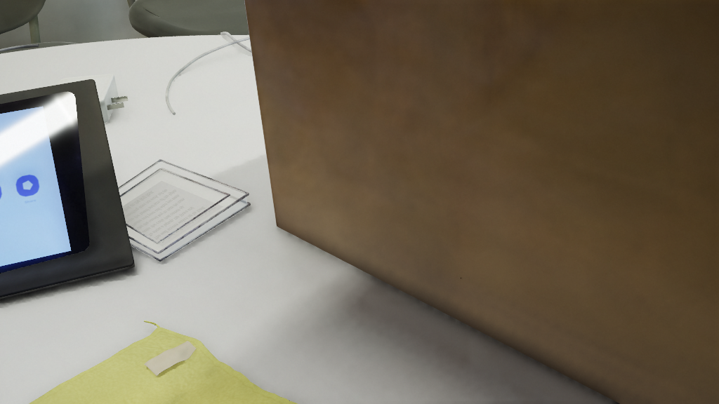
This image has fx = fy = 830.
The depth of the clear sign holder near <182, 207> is 74.3 cm.
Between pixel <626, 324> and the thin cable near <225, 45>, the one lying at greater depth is the thin cable near <225, 45>.
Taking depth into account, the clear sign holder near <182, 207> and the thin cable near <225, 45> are 45.8 cm apart.
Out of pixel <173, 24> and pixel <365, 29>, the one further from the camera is pixel <173, 24>.
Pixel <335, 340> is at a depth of 58.1 cm.
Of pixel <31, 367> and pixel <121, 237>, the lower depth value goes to pixel <31, 367>.
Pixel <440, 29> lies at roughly 50.2 cm from the camera.
